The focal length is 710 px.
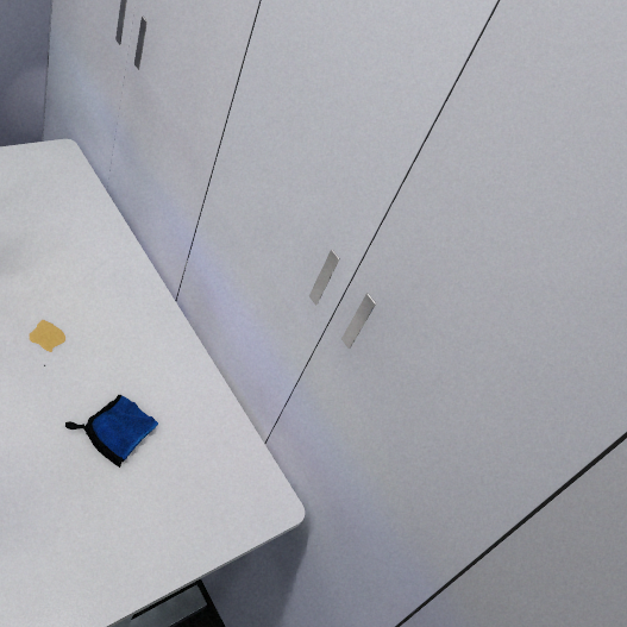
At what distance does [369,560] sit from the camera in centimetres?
131.8

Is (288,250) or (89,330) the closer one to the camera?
(288,250)

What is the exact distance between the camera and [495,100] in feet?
2.762

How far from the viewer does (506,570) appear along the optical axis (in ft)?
3.435

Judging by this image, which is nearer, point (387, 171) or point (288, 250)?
point (387, 171)

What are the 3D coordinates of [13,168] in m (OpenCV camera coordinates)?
(-0.763, -0.368, 1.745)

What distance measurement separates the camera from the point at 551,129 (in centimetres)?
79.6

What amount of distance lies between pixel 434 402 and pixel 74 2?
1.363 m

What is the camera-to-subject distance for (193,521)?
1321 mm

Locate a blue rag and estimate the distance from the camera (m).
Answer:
[112, 441], 1.348 m

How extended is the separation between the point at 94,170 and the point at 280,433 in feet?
3.042

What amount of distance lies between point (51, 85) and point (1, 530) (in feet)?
4.285

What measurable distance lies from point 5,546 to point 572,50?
1.122 meters

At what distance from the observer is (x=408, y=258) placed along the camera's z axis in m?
1.029

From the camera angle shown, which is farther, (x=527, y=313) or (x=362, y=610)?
(x=362, y=610)

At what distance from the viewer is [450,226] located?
95.1cm

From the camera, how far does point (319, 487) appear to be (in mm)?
1388

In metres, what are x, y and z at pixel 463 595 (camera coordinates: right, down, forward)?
(0.230, 0.433, 1.136)
